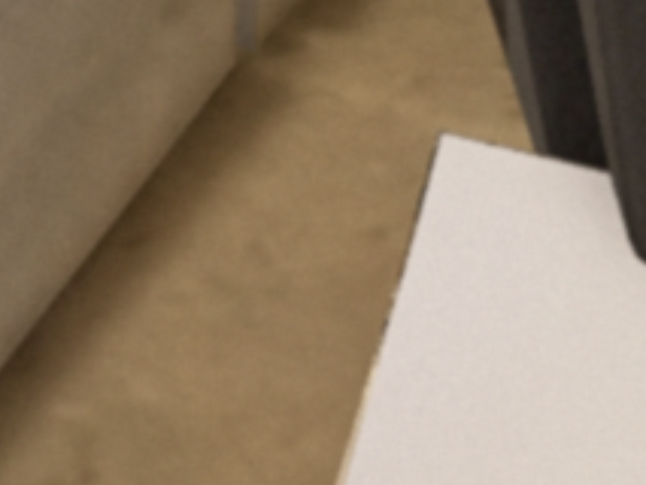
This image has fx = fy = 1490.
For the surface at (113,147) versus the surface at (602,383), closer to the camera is the surface at (602,383).
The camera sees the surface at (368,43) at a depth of 35.6 cm.
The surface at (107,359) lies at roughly 28.3 cm from the camera.
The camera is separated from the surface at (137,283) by 29.7 cm.
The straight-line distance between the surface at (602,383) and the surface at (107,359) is 14.7 cm.
